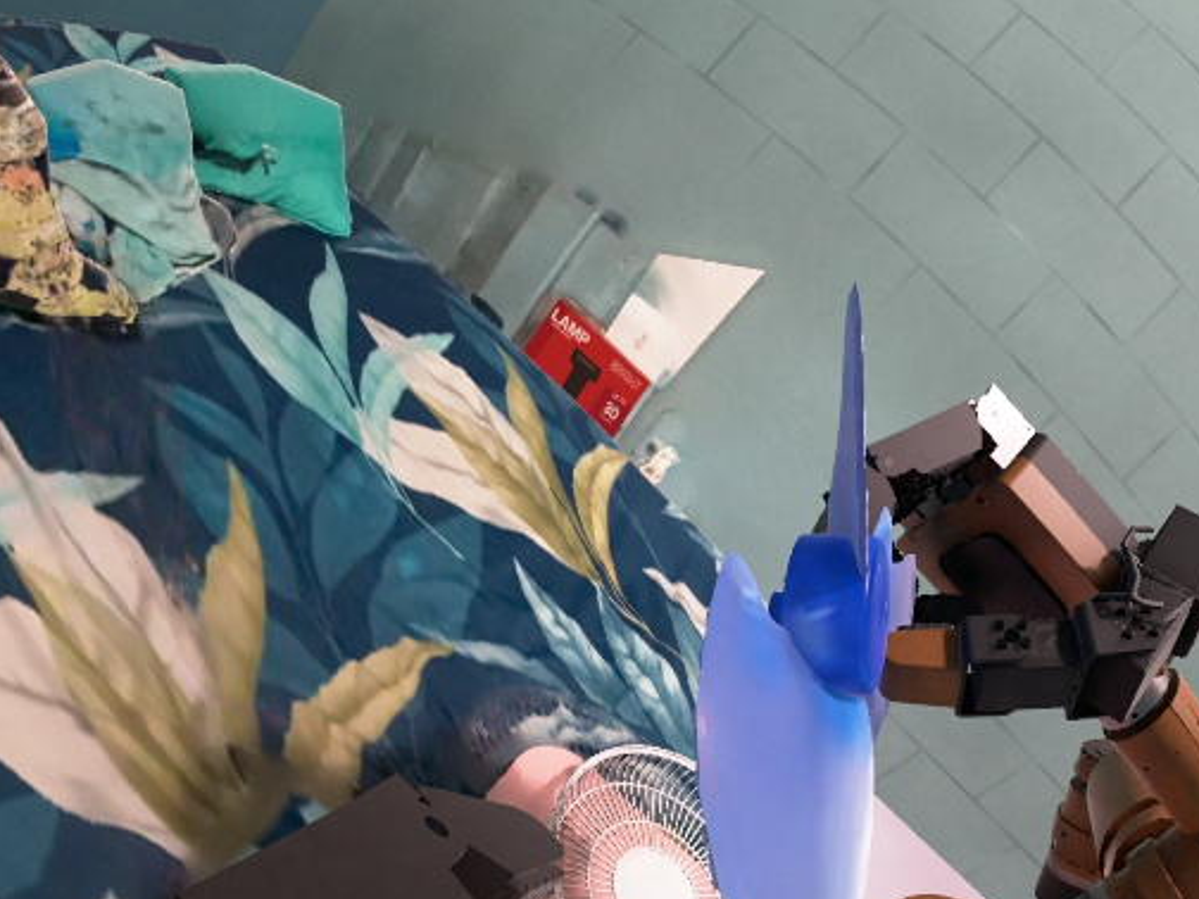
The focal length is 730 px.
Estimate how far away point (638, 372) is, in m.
1.39
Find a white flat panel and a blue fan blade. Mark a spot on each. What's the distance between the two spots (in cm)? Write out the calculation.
White flat panel: pixel (641, 329), depth ≈ 137.7 cm
Blue fan blade: pixel (798, 893), depth ≈ 15.4 cm
Gap across the image ≈ 41.3 cm
Depth gap = 137.7 - 15.4 = 122.3 cm
Total distance = sqrt(gap across the image^2 + depth gap^2) = sqrt(41.3^2 + 122.3^2) = 129.1 cm
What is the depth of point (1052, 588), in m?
0.29
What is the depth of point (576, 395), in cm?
143.5
